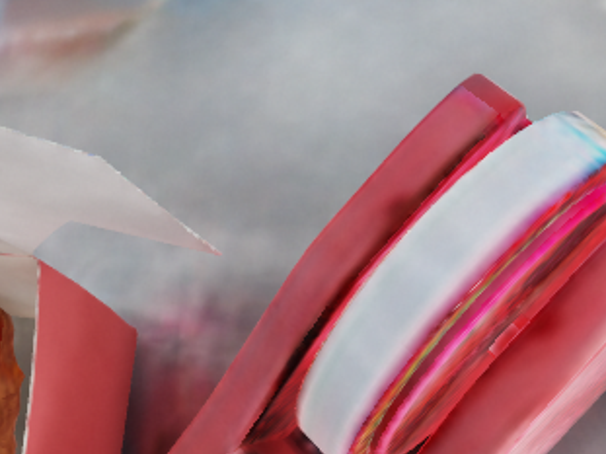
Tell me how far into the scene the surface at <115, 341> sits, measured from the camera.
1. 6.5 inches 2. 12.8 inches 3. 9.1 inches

3

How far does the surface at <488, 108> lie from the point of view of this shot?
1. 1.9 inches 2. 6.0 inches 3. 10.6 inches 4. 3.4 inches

2

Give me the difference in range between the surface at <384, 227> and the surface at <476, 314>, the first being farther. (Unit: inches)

1.1 inches

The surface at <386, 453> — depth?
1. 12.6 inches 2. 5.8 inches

2

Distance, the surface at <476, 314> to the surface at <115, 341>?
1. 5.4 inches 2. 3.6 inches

1

